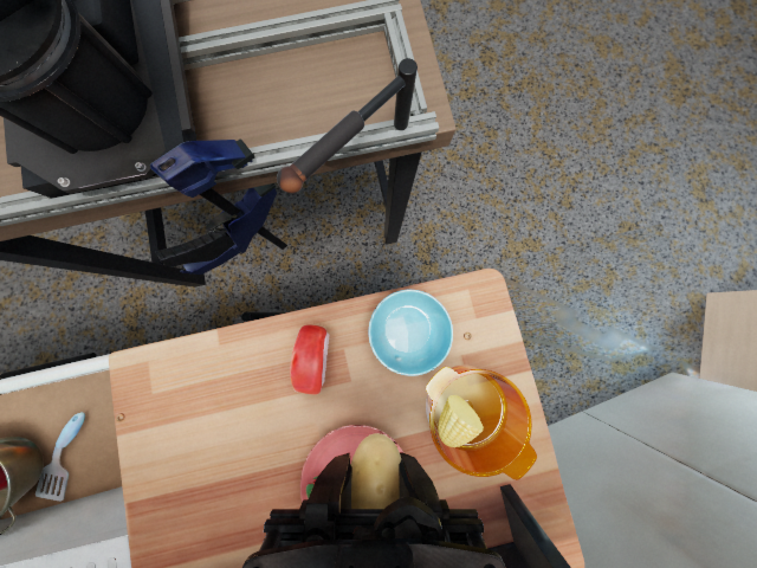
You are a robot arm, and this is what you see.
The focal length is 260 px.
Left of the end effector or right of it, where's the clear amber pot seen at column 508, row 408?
right
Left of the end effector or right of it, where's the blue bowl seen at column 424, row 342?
right
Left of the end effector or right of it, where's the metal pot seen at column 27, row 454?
left
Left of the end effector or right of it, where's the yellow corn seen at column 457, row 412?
right
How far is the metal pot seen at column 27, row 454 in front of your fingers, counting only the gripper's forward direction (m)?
0.147
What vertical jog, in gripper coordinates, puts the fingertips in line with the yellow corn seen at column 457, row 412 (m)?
0.019 up
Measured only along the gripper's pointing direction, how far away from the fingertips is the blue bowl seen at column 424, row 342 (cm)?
7.6
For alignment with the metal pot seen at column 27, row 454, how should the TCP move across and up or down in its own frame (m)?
0.402 left and 0.061 down
